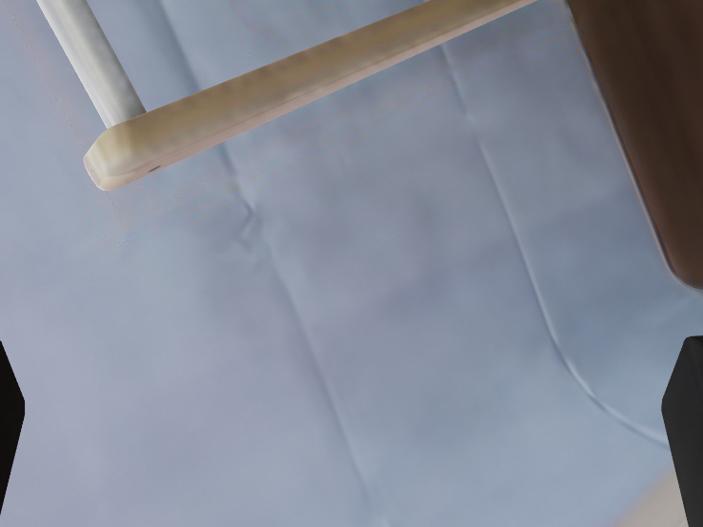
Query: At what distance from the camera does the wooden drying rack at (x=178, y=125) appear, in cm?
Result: I'd estimate 21.4 cm.
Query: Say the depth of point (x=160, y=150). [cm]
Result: It's roughly 21.0 cm from the lens.
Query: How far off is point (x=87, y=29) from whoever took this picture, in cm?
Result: Close to 21.5 cm.
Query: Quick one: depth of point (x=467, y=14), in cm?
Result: Approximately 28.5 cm.
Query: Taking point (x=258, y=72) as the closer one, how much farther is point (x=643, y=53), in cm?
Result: About 35.8 cm.
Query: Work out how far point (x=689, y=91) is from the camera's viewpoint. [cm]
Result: 57.4 cm.
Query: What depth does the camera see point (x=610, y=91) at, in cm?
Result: I'd estimate 63.2 cm.
